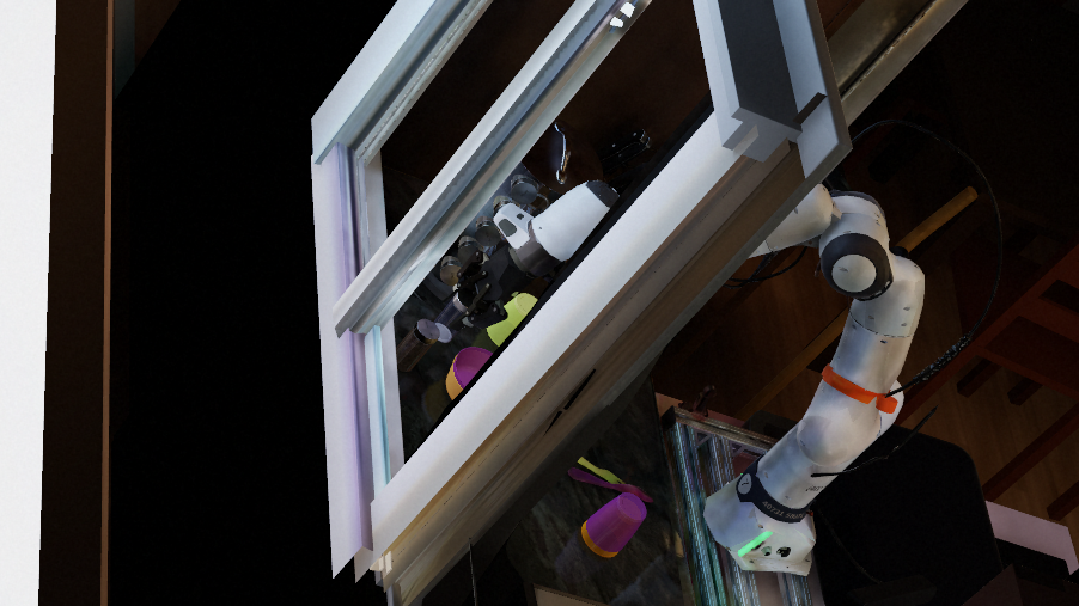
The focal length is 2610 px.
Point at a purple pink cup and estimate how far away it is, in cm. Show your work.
Position in the image: (607, 533)
Edges: (595, 543), (639, 499)
Apparent span = sqrt((639 - 595)^2 + (543 - 499)^2) = 62 px
Physical span ≈ 10.4 cm
Distance from the camera = focal length * physical span / apparent span = 2610 * 10.4 / 62 = 437.8 cm
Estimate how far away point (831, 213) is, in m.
4.132
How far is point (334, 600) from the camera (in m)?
4.066
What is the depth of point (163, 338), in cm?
515.7
